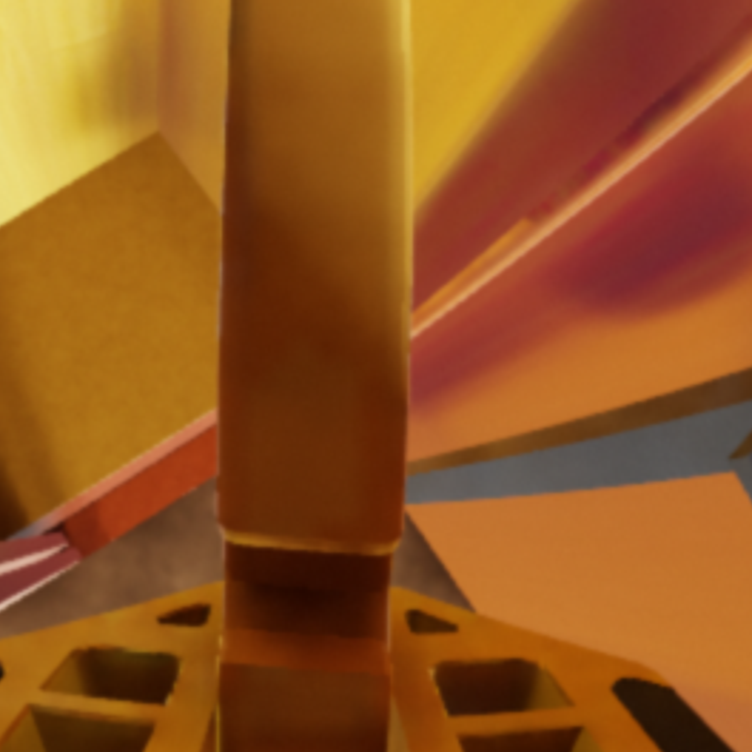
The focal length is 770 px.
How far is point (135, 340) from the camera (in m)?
1.229
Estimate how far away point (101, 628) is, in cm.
7.1
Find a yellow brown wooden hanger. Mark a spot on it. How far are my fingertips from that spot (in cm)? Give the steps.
Where the fingertips would meet: at (302, 615), depth ≈ 8.9 cm
Yellow brown wooden hanger: at (306, 129), depth ≈ 5.6 cm
Forward = object depth - fingertip depth = 5.6 - 8.9 = -3.3 cm
Right of the fingertips ≈ -0.1 cm
Down from the fingertips ≈ -5.3 cm
Total distance = √(forward² + right² + down²) = √((-3.3)² + (-0.1)² + (-5.3)²) = 6.2 cm
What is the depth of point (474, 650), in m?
0.067
